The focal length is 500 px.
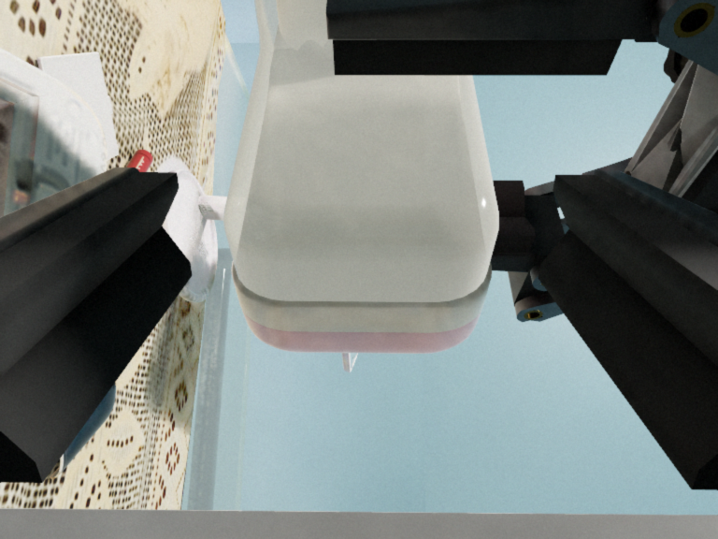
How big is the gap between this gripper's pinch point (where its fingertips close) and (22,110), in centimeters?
14.5

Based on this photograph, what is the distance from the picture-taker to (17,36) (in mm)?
265

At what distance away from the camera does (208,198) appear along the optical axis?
20.71 inches

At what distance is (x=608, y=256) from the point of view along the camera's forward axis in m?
0.081

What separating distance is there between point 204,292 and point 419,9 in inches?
19.44

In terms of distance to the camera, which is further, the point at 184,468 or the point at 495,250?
the point at 184,468

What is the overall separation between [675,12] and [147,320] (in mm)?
100

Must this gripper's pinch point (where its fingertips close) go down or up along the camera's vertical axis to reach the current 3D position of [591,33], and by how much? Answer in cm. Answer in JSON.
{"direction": "up", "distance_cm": 3.0}

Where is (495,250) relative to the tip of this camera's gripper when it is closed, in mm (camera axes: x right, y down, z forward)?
(38, 7, 36)

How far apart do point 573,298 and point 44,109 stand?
0.625 ft

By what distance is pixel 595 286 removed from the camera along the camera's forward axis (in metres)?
0.084

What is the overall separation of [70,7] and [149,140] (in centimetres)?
12.7

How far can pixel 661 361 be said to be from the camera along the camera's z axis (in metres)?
0.065

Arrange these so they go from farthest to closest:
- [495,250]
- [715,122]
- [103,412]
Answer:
[103,412] > [495,250] > [715,122]

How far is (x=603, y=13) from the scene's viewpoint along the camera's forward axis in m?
0.088

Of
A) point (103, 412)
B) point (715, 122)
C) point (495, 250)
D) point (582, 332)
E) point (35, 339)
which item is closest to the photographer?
point (35, 339)

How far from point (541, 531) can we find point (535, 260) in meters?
0.131

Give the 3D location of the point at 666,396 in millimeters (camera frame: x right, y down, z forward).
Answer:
(38, 16, 62)

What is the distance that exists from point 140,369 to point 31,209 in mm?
381

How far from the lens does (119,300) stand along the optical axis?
0.078 metres

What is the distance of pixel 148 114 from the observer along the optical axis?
42.7 cm

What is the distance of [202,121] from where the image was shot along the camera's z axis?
56.8 cm

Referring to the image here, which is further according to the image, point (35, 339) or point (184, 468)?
point (184, 468)

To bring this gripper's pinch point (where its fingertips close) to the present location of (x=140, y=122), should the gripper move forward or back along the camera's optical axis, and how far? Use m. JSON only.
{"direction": "forward", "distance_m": 0.304}

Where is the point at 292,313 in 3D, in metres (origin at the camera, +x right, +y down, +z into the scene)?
(-0.013, 0.009, 0.099)

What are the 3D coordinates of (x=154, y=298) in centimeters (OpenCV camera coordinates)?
(-3.5, 0.5, 8.7)

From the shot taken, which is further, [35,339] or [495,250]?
[495,250]
